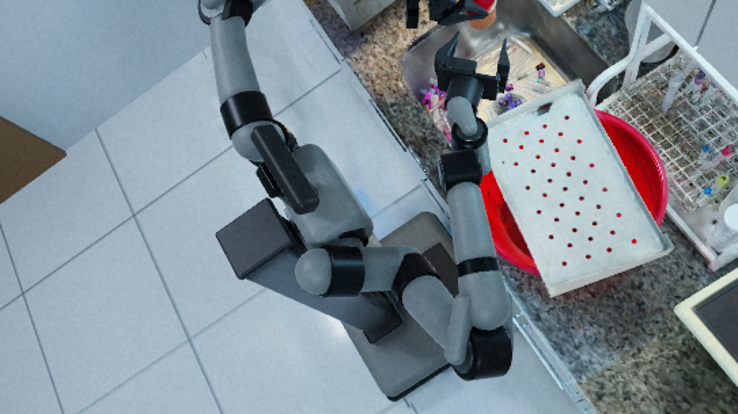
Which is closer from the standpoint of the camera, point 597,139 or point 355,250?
point 355,250

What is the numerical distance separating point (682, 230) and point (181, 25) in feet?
7.280

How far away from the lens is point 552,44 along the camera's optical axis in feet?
5.266

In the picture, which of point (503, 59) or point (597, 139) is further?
point (597, 139)

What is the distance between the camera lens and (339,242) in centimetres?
113.1

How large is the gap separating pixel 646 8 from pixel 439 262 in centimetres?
120.2

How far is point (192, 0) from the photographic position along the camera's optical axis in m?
2.654

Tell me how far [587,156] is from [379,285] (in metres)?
0.454

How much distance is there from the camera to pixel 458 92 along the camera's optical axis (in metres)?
1.055

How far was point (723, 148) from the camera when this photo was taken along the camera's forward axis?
1.147m

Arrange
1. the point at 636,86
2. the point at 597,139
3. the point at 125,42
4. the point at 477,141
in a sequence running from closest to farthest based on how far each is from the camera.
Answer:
the point at 477,141
the point at 597,139
the point at 636,86
the point at 125,42

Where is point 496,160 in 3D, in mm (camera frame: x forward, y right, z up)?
(1242, 244, 88)

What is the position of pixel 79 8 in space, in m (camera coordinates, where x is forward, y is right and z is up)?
(2.394, -1.118, 0.765)

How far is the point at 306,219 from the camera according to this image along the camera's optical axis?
3.717ft

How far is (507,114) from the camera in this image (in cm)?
124.4

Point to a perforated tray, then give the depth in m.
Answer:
(515, 192), 1.216 m

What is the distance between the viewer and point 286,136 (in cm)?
120.3

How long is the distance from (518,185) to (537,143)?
9.1 cm
